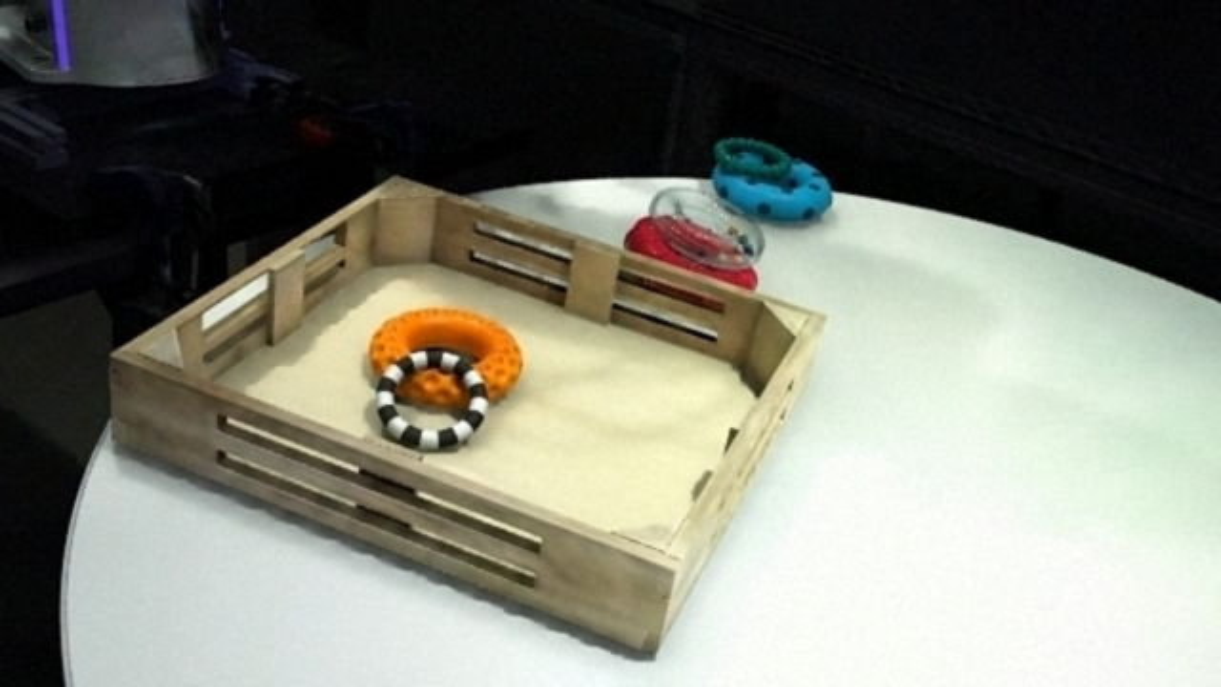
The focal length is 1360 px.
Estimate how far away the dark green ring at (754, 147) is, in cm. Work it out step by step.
Real size ≈ 6.3 cm
Edges: (713, 151), (791, 167)
Apparent size = √((791 - 713)² + (167 - 151)²) = 80 px
Distance from the camera = focal length × real size / apparent size = 1360 × 6.3 / 80 = 107.1 cm
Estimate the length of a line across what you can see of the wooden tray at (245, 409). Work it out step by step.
Real size ≈ 30.8 cm
Edges: (227, 281), (747, 488)
Apparent size = √((747 - 227)² + (488 - 281)²) = 560 px
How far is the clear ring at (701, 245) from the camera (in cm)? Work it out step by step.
Real size ≈ 8.2 cm
Edges: (652, 201), (760, 255)
Apparent size = √((760 - 652)² + (255 - 201)²) = 121 px
Distance from the camera = focal length × real size / apparent size = 1360 × 8.2 / 121 = 92.2 cm
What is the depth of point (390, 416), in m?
0.726
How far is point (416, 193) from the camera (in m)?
0.883
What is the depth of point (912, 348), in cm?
92.3
